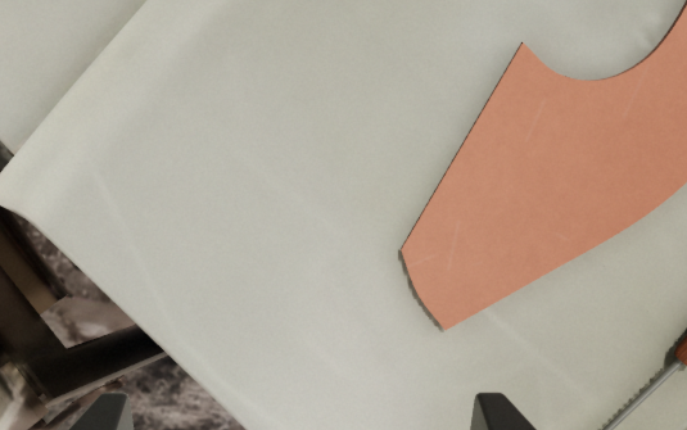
If I'm looking through this camera, how far away is the surface at (x=574, y=116) (mm)? Format: JSON
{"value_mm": 259}
Compute the norm of the vector from the surface at (x=295, y=277) to the surface at (x=491, y=16). In mm, please. Format: JSON
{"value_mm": 95}
Give the 3D distance separating the surface at (x=483, y=315) and the surface at (x=172, y=57). In mm, please. Format: JSON
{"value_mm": 119}
Please report the distance between the lens and the surface at (x=172, y=57). In mm, please. Format: JSON
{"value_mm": 263}
